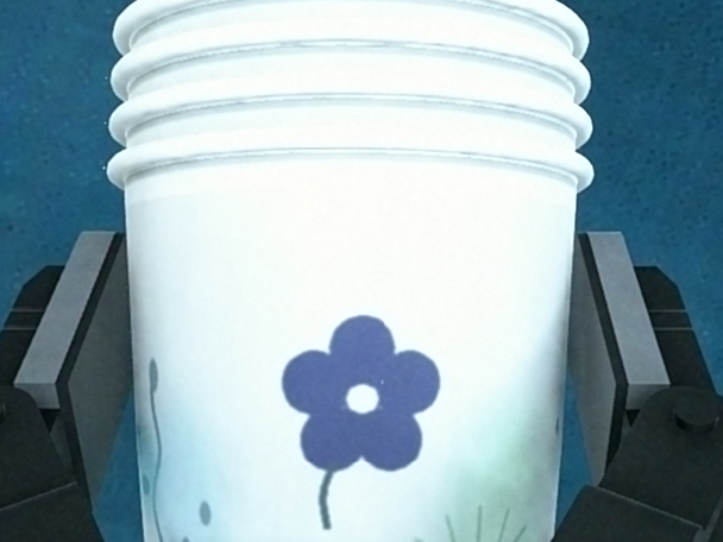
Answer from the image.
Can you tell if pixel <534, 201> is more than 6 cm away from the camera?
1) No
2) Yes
2
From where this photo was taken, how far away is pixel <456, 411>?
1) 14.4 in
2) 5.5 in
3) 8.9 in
2
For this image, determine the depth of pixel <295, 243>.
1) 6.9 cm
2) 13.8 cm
2
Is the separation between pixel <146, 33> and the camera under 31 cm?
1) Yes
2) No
1
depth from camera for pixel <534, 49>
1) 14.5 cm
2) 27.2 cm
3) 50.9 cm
1
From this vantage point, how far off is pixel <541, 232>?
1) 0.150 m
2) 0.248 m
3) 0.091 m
1
